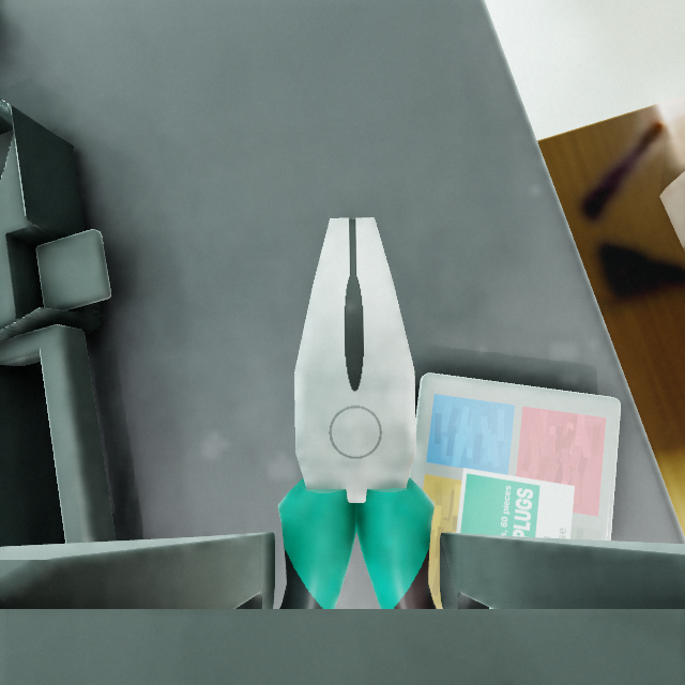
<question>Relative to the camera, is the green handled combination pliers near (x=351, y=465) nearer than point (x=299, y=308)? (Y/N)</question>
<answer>Y</answer>
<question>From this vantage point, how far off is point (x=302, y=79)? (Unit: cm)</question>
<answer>Depth: 20.9 centimetres.</answer>
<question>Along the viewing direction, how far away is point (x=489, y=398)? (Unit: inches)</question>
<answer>Estimated at 6.3 inches.</answer>
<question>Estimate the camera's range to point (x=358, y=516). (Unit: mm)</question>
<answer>Point (x=358, y=516) sits about 86 millimetres away.</answer>
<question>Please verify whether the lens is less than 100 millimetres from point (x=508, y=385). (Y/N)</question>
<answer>N</answer>
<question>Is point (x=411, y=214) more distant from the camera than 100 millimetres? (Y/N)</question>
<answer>Y</answer>
